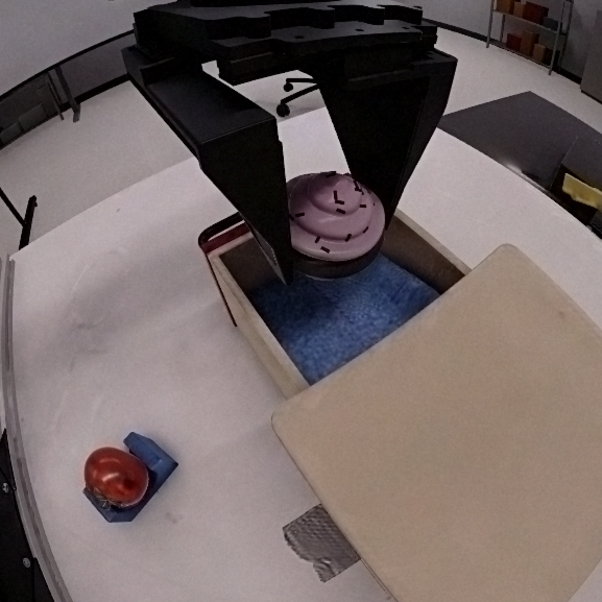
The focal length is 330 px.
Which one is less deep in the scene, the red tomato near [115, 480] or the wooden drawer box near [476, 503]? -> the wooden drawer box
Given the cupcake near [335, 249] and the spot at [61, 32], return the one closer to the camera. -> the cupcake near [335, 249]
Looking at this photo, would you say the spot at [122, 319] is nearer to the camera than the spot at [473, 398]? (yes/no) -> no
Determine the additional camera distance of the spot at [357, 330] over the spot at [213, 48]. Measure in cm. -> 14 centimetres
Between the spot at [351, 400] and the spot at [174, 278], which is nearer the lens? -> the spot at [351, 400]
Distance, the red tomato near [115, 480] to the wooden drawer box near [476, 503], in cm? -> 18 centimetres
